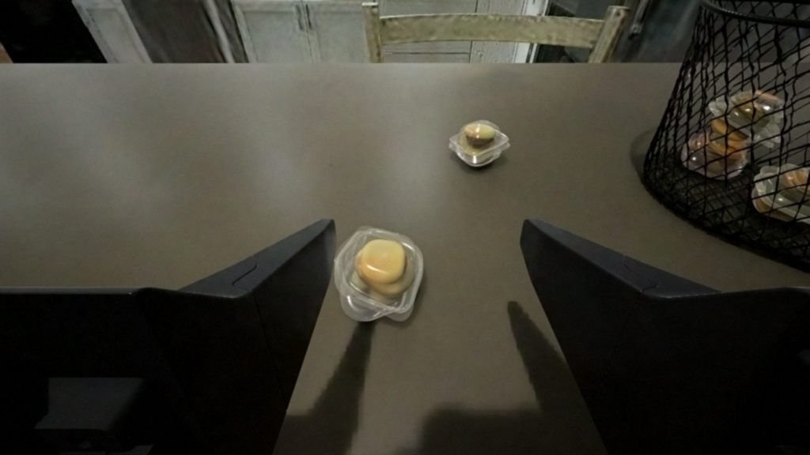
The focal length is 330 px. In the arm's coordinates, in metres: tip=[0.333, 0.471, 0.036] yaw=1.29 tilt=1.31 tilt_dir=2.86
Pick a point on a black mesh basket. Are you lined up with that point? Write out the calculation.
Black mesh basket: pixel (678, 208)
Where the gripper would land if it went straight down: (421, 324)
Gap right in the image ≈ 0.171 m
Gap up in the image ≈ 0.085 m
Image right, in the arm's axes = (cos(yaw), sin(yaw)) = (cos(1.29), sin(1.29)) = (0.277, 0.961)
Image up, in the arm's axes = (-sin(yaw), cos(yaw)) = (-0.961, 0.277)
Move = gap right * image right + gap up * image up = 0.171 * (0.277, 0.961) + 0.085 * (-0.961, 0.277) = (-0.034, 0.188) m
New position = tip + move = (0.333, 0.471) + (-0.034, 0.188) = (0.299, 0.659) m
Length of the move = sqrt((-0.034)^2 + 0.188^2) = 0.191 m
Lined up (within 0.02 m)? 0.191 >= 0.02, so no
